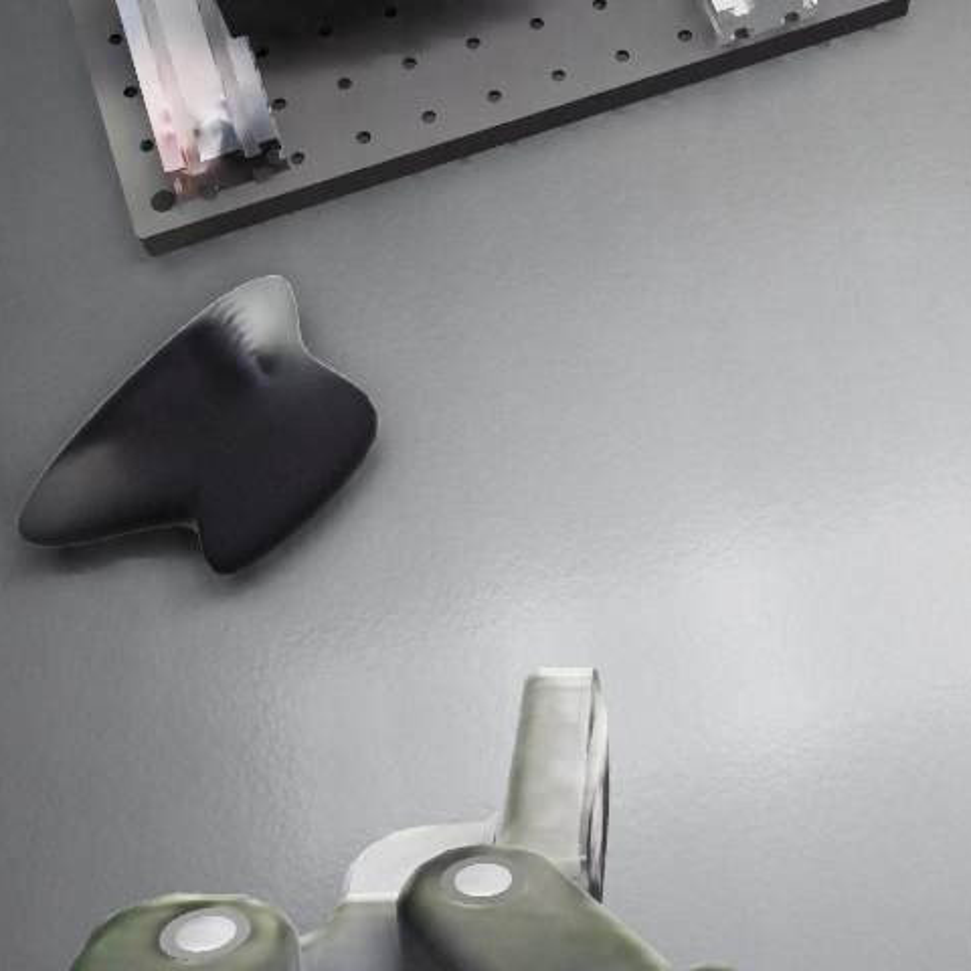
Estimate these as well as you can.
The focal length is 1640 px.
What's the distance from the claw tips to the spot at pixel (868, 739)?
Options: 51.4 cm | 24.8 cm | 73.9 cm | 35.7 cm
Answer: 35.7 cm
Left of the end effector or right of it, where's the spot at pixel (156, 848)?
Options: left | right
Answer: left
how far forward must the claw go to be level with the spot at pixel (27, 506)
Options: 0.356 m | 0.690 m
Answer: 0.356 m
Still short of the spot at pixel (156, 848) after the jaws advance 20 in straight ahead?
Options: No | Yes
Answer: No
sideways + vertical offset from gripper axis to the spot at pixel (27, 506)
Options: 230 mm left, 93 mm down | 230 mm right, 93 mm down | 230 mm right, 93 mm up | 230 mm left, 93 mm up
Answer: 230 mm left, 93 mm down
